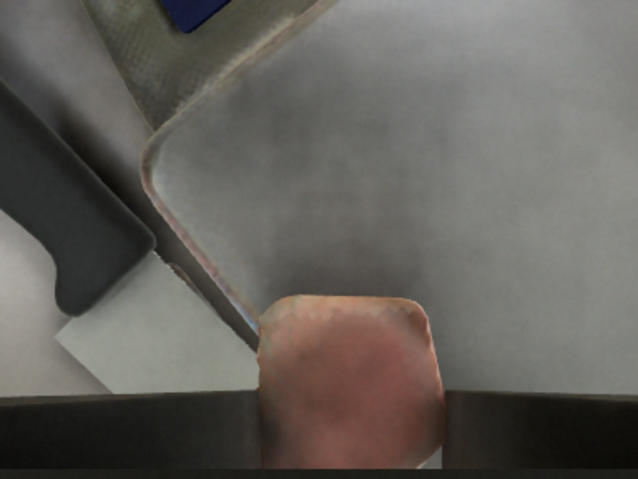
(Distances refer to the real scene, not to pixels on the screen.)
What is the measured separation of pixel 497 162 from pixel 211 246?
5.4 centimetres

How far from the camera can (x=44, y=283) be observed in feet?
0.803

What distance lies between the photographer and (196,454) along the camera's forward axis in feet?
0.212

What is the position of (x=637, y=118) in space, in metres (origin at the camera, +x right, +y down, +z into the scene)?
(0.056, -0.021, 0.120)

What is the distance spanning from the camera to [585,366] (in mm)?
127

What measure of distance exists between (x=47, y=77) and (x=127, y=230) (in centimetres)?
6.0

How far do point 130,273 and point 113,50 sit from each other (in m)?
0.087

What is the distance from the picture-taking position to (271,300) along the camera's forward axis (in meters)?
0.129

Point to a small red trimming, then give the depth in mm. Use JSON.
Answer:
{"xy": [338, 398], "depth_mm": 98}

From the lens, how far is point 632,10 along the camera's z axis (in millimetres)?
117

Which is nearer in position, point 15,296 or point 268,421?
point 268,421

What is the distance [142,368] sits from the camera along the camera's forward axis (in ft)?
0.773

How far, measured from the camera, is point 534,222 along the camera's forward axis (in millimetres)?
124

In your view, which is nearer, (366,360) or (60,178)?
(366,360)

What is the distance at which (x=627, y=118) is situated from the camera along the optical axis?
4.72 inches

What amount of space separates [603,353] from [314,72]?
0.074 metres

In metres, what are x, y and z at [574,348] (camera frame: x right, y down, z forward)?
(0.047, 0.020, 0.127)

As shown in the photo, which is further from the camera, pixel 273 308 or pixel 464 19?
pixel 464 19
